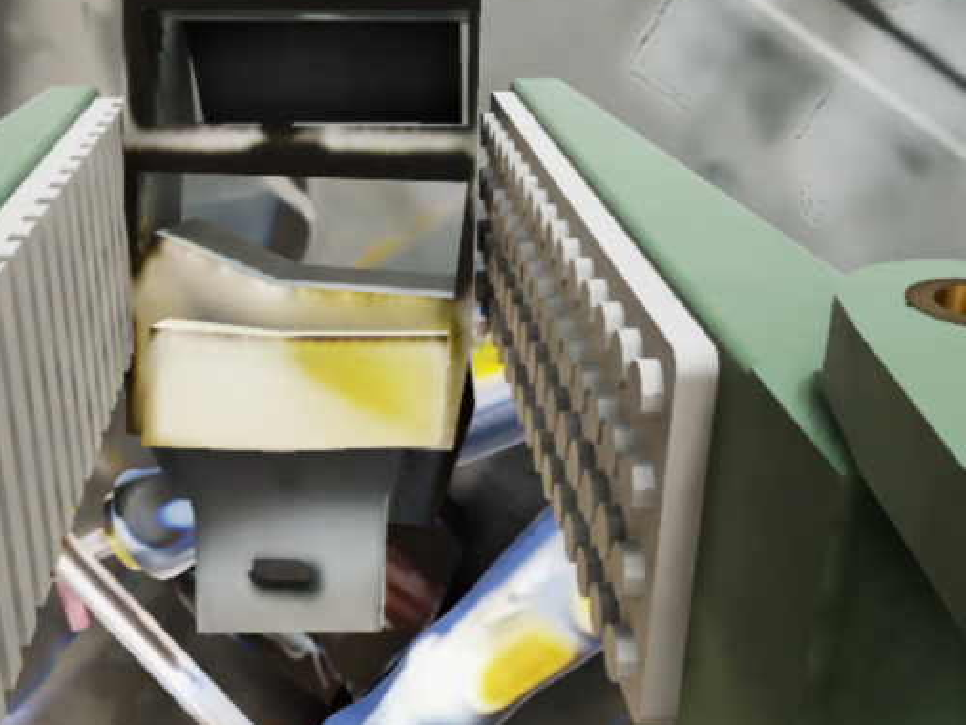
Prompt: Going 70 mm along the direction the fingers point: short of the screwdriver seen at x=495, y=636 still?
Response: No

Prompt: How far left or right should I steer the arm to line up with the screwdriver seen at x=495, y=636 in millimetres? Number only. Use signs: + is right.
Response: +29

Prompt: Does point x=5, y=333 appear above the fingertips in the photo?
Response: No

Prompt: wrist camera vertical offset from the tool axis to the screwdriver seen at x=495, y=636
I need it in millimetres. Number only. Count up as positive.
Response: -86

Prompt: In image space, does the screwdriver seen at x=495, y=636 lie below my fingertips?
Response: Yes

